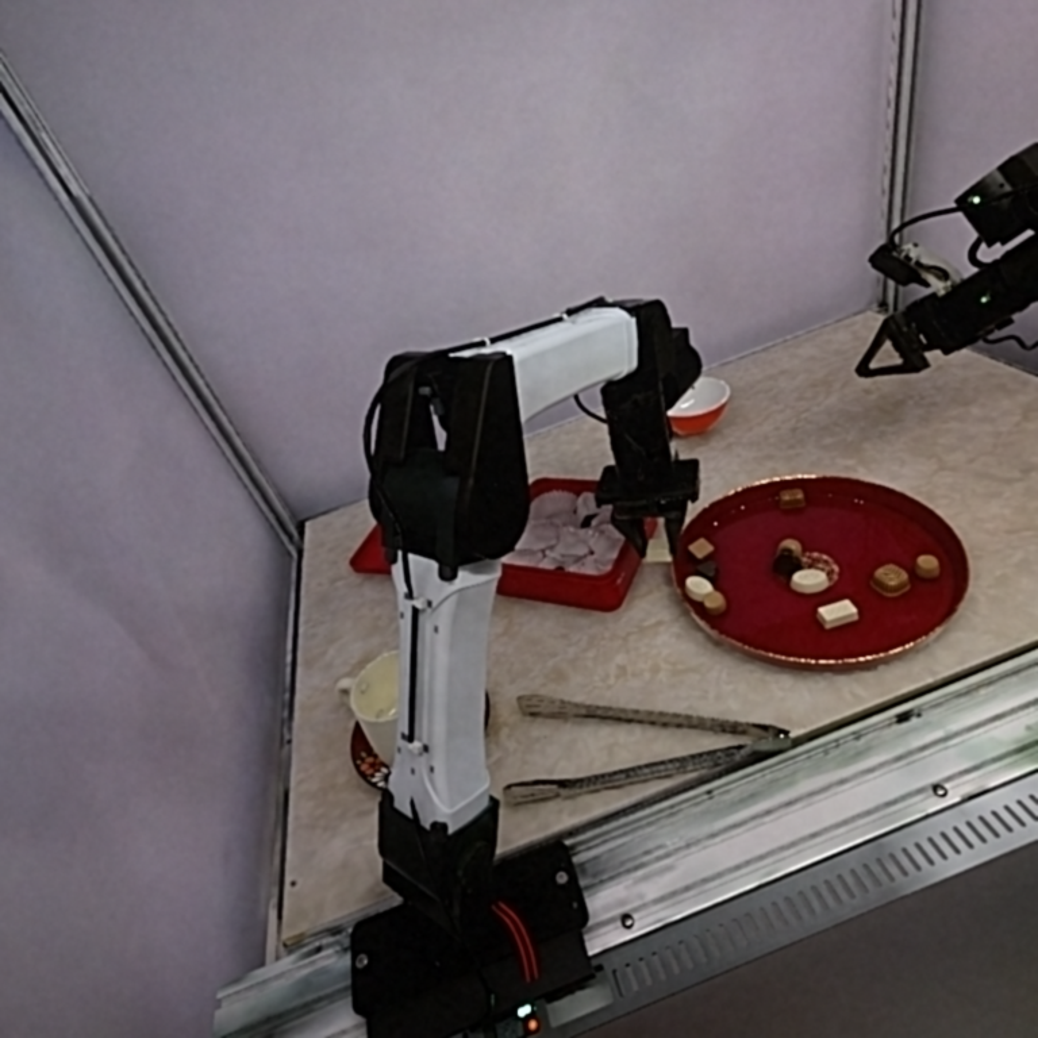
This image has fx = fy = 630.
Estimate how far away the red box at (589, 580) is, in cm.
81.6
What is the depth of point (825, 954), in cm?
45.3
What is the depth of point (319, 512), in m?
1.191
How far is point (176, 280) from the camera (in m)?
0.931
